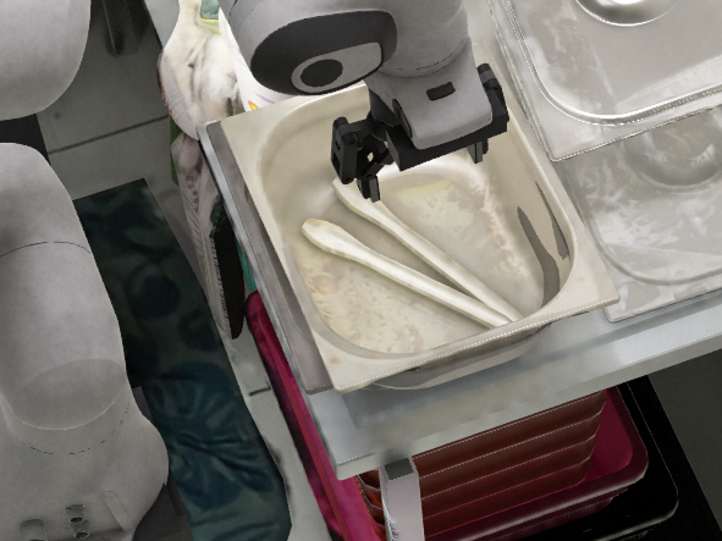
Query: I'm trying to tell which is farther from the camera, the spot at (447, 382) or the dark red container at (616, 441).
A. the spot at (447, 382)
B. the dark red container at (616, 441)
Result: B. the dark red container at (616, 441)
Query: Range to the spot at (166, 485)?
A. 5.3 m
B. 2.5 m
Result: B. 2.5 m
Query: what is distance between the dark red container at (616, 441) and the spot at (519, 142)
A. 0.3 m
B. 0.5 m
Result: B. 0.5 m
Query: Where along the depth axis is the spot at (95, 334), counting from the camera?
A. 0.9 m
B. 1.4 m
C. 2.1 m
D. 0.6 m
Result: C. 2.1 m
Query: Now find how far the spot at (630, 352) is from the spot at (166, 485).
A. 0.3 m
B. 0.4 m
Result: B. 0.4 m
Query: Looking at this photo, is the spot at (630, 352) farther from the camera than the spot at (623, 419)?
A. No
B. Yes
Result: A. No
